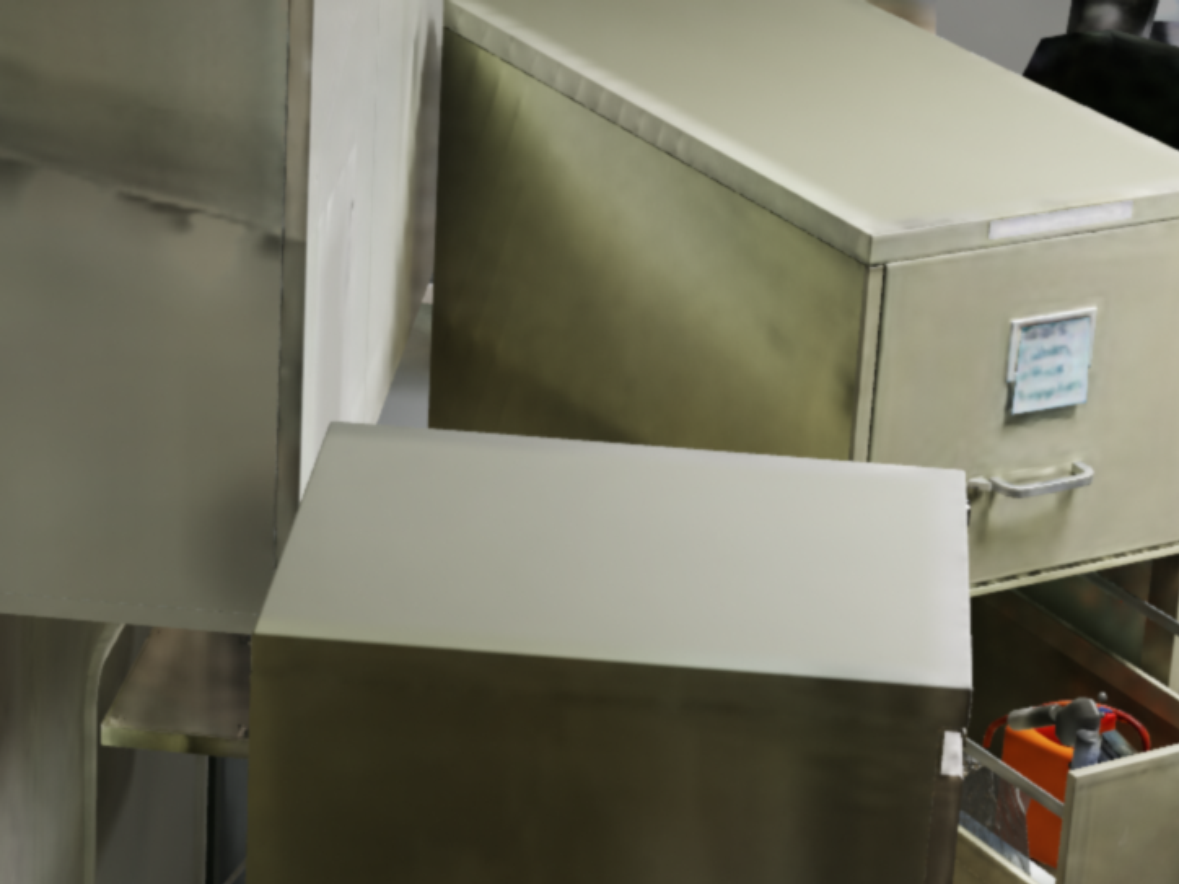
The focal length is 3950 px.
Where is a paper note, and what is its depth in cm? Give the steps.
Pixel: (1041, 367)
Edges: (1049, 408), (1052, 322)
Span in the image = √((1052 − 1049)² + (408 − 322)²) = 86 px
Actual span ≈ 7.5 cm
Depth = focal length × actual span / span in the image = 3950 × 7.5 / 86 = 344.5 cm
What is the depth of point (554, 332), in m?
3.592
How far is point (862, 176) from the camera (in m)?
3.269
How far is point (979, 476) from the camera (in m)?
3.293
